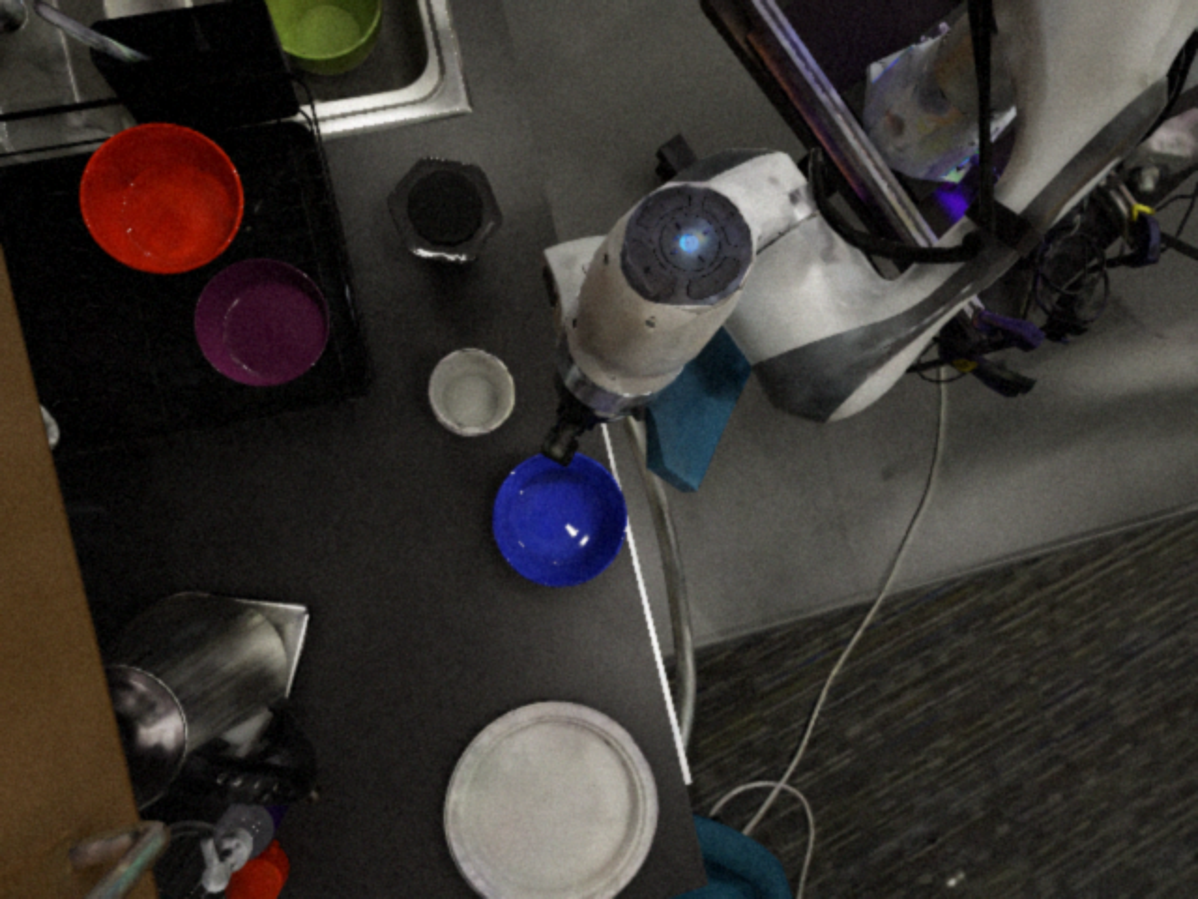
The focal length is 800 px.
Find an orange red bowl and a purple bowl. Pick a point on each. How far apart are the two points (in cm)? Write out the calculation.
Orange red bowl: at (191, 190), depth ≈ 78.1 cm
Purple bowl: at (251, 317), depth ≈ 78.5 cm
Gap in the image plane ≈ 13.5 cm
Depth gap = 78.5 − 78.1 = 0.4 cm
Straight-line distance = √(gap in the image plane² + depth gap²) = √(13.5² + 0.4²) = 13.5 cm
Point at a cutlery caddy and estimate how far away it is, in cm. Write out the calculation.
Position in the image: (203, 55)
Edge pixels: (103, 78), (282, 50)
Apparent size = √((282 − 103)² + (78 − 50)²) = 181 px
Physical size ≈ 15.3 cm
Distance from the camera = focal length × physical size ÷ apparent size = 800 × 15.3 ÷ 181 = 67.6 cm
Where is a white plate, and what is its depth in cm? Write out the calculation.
Position in the image: (543, 795)
Edge pixels: (445, 800), (657, 800)
Apparent size = 657 − 445 = 212 px
Physical size ≈ 22.2 cm
Distance from the camera = focal length × physical size ÷ apparent size = 800 × 22.2 ÷ 212 = 83.8 cm
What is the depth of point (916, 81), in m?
0.917
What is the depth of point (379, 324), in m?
0.854
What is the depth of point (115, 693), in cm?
58.3
